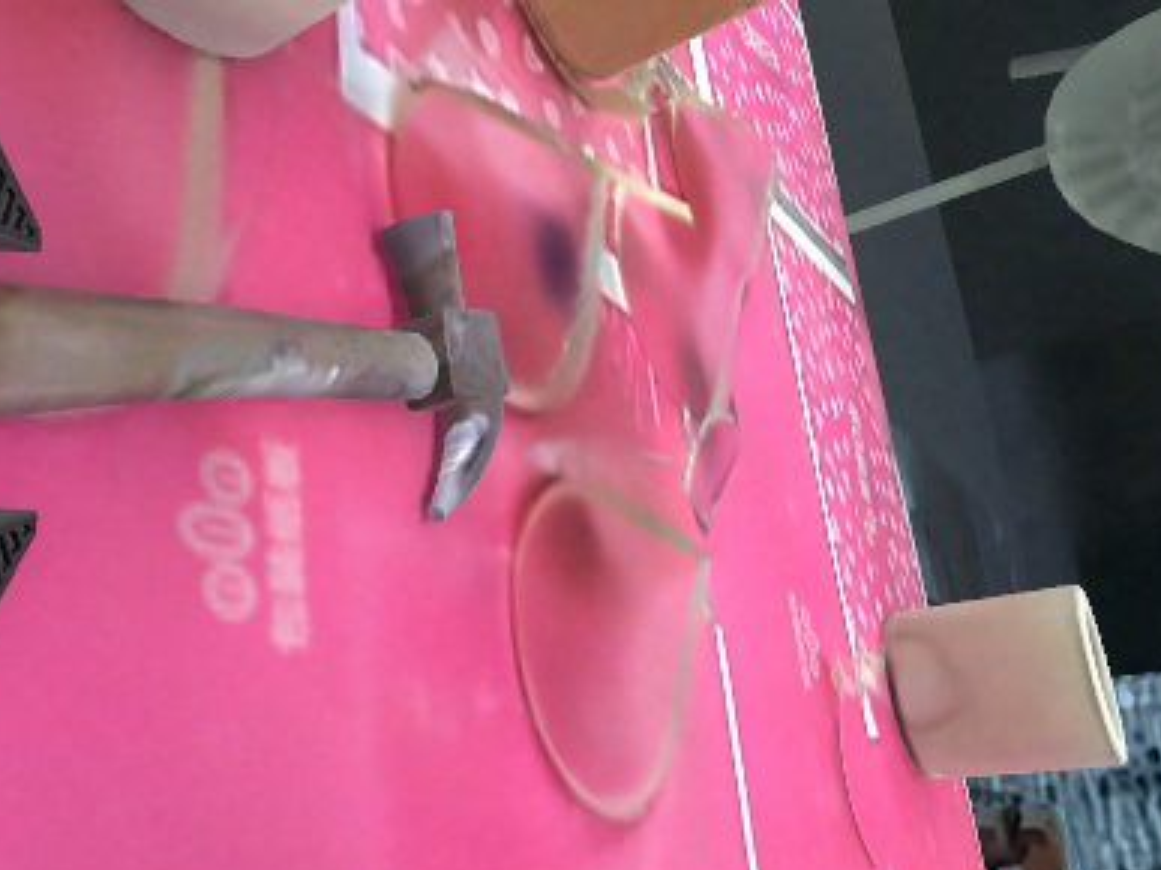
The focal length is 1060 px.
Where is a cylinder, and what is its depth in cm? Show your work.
Location: (1027, 655)
Edges: (988, 597), (1015, 773)
Span in pixels = sqrt((1015 - 988)**2 + (773 - 597)**2) = 178 px
True span ~ 12.4 cm
Distance from the camera = focal length * true span / span in pixels = 1060 * 12.4 / 178 = 73.8 cm
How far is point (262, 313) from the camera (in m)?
0.29
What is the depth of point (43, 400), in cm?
22.7
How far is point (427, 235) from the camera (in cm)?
35.0
